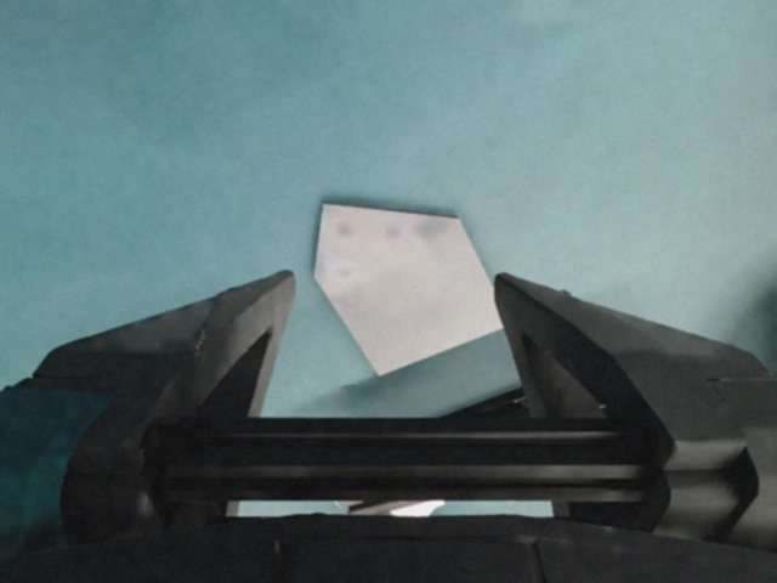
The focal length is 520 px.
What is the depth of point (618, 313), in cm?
11.7
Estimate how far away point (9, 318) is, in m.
0.24
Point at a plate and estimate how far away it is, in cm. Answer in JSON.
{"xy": [386, 301], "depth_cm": 23.2}
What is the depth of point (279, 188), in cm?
20.5
